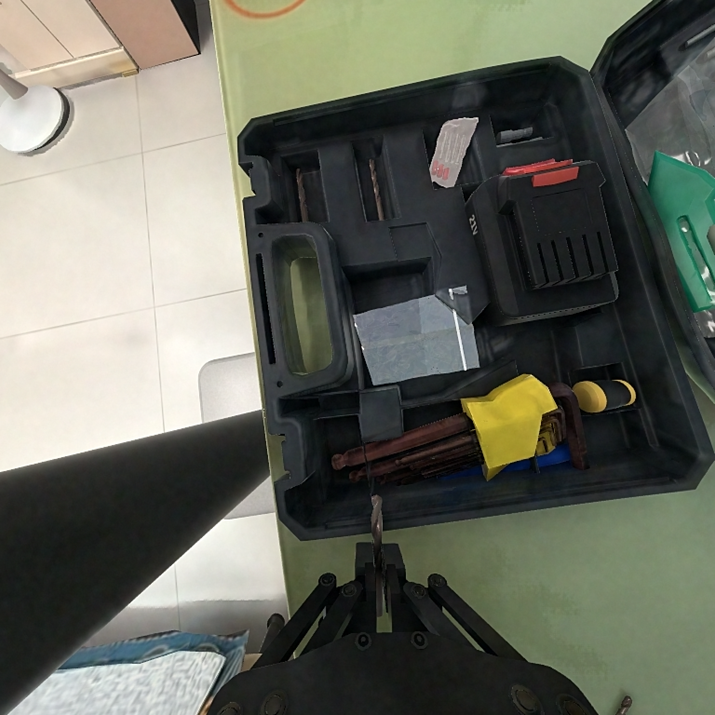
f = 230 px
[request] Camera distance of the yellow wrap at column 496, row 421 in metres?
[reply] 0.135
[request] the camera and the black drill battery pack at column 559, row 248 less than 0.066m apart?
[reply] no
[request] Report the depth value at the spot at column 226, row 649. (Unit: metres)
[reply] 0.661
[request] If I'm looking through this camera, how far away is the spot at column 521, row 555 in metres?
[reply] 0.167
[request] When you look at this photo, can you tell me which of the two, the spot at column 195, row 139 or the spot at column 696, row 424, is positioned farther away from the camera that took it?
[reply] spot at column 195, row 139
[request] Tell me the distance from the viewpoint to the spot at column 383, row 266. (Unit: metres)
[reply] 0.170
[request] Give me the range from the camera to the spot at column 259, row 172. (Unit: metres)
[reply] 0.162
